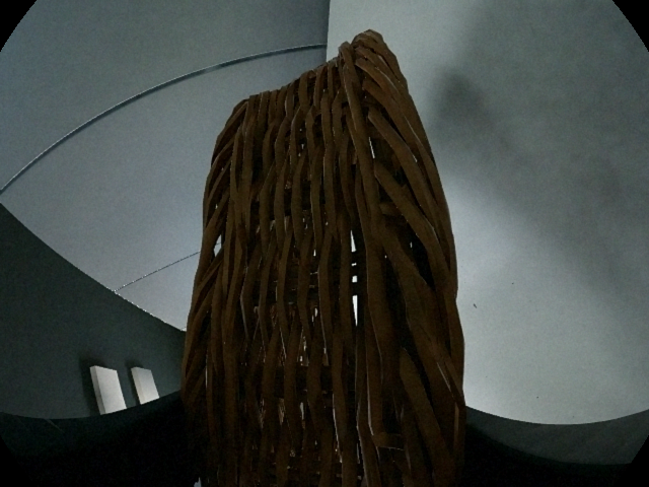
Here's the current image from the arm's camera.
(1) Tell me how far into the scene the surface at 202,17 sits, measured from the camera. Report lengths in cm.
Solution: Looks like 20.0 cm.
(2) Measure how far the basket seen at 402,407 and the surface at 202,17 are from each other. Report lengths in cm.
Solution: I'd say 37.2 cm.
(3) Measure the surface at 184,190 to the surface at 194,246, straight line. Report lengths in cm.
Solution: Straight line: 17.5 cm.
